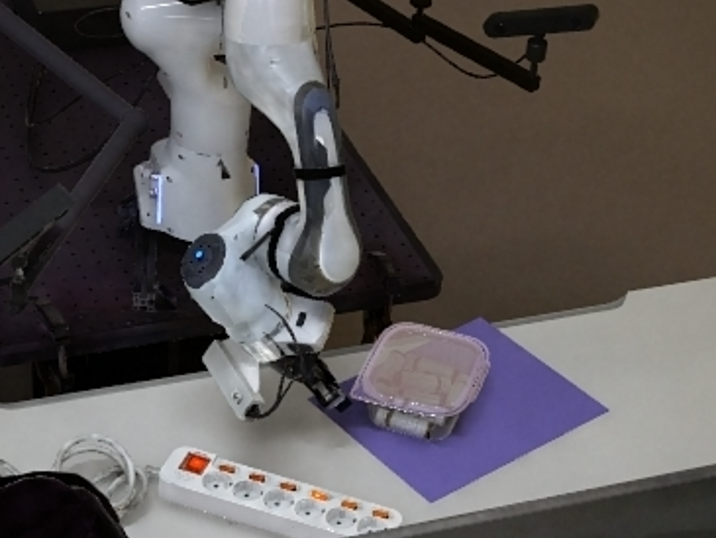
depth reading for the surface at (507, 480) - 2.9 meters.
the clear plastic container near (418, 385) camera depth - 2.9 meters.
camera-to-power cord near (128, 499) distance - 2.7 meters.
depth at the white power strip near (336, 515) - 2.7 meters.
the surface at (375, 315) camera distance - 3.2 meters.
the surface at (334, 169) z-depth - 2.6 meters.
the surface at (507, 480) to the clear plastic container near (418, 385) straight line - 0.2 meters.
